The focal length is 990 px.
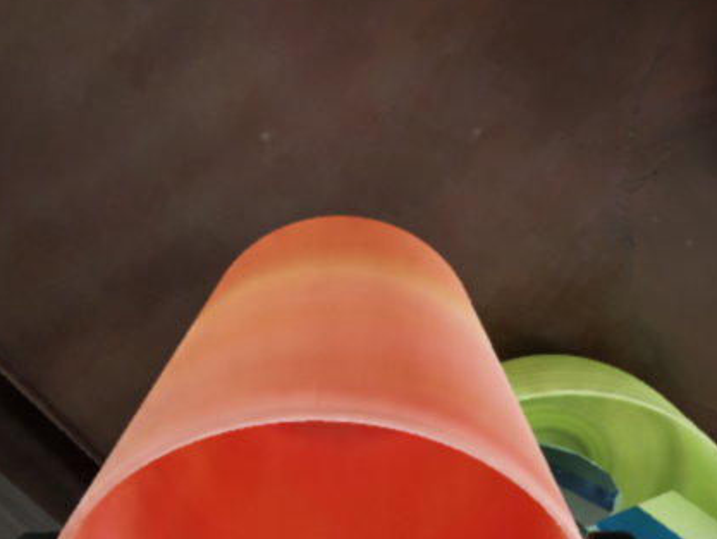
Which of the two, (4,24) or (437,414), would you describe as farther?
(4,24)

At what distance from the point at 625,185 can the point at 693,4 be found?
5.8cm

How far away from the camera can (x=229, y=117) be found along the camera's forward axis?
313 mm

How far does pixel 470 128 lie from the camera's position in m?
0.311

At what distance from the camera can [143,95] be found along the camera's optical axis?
0.311 m

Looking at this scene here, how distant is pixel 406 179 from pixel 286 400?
0.678 feet

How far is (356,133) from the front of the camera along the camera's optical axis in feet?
1.028

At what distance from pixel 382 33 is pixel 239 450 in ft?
0.490

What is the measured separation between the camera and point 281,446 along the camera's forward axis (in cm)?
21.1

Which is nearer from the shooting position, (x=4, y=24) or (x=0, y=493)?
(x=4, y=24)

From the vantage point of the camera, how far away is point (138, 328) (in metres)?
0.346

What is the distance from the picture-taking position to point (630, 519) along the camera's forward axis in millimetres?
313

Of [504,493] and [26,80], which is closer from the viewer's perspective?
[504,493]

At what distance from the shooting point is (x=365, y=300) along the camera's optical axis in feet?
0.494

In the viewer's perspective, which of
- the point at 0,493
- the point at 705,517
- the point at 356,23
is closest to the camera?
the point at 356,23

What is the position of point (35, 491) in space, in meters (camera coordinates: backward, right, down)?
(-0.433, -0.142, 0.097)

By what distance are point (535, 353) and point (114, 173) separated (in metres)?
0.155

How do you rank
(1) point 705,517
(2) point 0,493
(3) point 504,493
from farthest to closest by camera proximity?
1. (2) point 0,493
2. (1) point 705,517
3. (3) point 504,493

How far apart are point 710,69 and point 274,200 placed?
142mm

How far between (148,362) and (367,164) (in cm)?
10.8

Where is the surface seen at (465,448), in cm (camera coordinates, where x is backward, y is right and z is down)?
(-11.7, 1.3, 2.1)

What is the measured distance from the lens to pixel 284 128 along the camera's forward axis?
31.4 cm

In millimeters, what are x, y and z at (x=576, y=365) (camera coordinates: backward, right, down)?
(-317, 70, 31)
